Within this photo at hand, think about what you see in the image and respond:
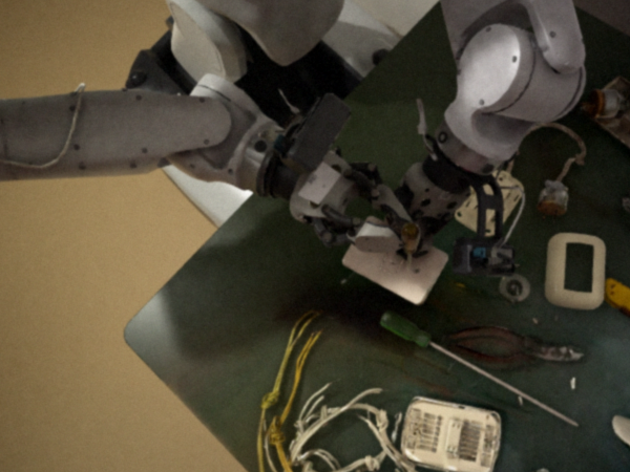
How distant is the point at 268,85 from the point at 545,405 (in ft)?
2.874

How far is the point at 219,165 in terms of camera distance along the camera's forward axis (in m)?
0.591

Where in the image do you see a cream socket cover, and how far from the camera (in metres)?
(551, 294), 0.663 metres

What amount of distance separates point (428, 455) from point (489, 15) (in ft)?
1.601

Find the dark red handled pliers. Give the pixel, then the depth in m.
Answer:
(553, 350), 0.649 m

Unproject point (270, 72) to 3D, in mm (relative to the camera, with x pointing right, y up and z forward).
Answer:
(-99, 361, 1207)

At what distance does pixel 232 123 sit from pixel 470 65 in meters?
0.248

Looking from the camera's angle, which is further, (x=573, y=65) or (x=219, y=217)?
(x=219, y=217)

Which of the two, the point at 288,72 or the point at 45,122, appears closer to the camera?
the point at 45,122

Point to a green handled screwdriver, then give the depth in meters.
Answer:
(422, 339), 0.673 meters

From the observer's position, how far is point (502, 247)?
557 millimetres

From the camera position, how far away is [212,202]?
120.2 cm

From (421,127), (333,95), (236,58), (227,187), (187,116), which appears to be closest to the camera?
(333,95)

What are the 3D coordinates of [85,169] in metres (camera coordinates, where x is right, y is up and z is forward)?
(-0.228, 0.066, 0.545)

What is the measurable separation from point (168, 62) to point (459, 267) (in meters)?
1.149

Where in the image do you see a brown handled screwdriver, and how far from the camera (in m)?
[414, 234], 0.510 m

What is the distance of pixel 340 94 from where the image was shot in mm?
1324

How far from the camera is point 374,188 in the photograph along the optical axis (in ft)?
1.761

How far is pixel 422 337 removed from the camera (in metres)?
0.674

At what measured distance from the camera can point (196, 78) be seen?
1136mm

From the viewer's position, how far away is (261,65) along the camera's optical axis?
46.68 inches
